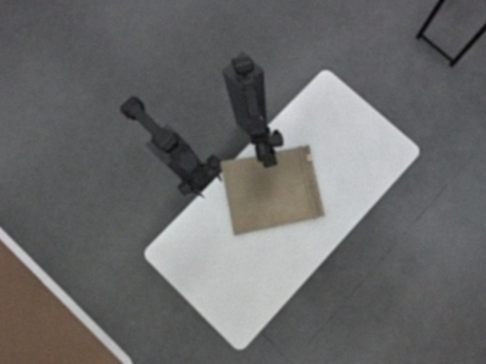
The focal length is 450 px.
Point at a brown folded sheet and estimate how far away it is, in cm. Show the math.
Position in the image: (253, 203)
Endpoints: (228, 198), (316, 180)
Apparent size = √((316 - 228)² + (198 - 180)²) = 90 px
Physical size ≈ 40.2 cm
Depth = focal length · physical size / apparent size = 450 · 40.2 / 90 = 201.0 cm
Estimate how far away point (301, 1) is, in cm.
308.9
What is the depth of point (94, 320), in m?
2.639
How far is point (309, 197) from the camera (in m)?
1.991
